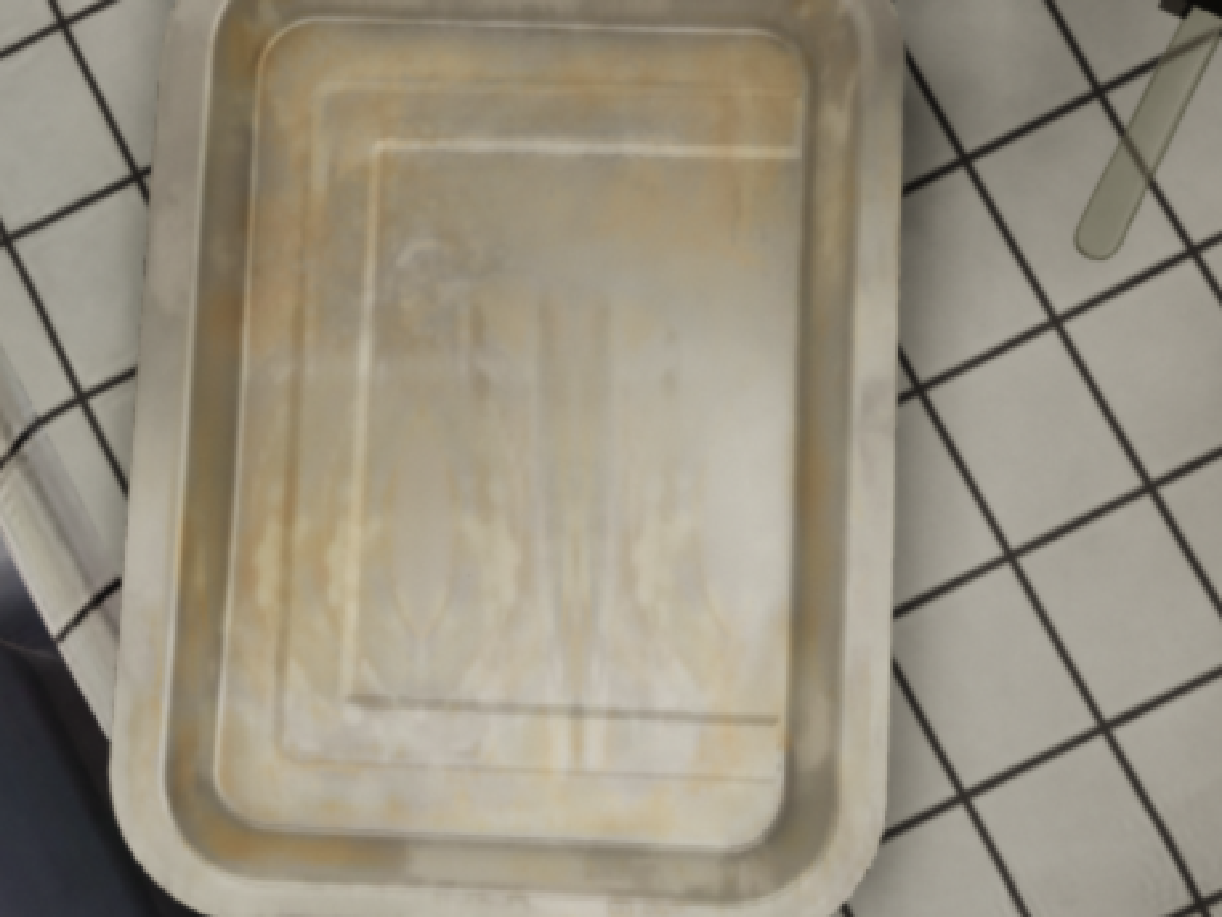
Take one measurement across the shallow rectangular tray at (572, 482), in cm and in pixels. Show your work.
Physical size: about 18.7 cm
Edges: (130, 460), (894, 478)
Size in the image = sqrt((894 - 130)^2 + (478 - 460)^2) = 764 px
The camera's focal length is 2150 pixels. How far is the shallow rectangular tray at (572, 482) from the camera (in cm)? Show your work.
Distance = focal length * physical size / size in the image = 2150 * 18.7 / 764 = 52.6 cm
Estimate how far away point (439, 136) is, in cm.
55.3
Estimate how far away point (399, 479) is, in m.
0.54
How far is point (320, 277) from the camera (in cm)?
55.1
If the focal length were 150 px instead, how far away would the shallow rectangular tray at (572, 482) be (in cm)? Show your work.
Distance = focal length * physical size / size in the image = 150 * 18.7 / 764 = 3.7 cm
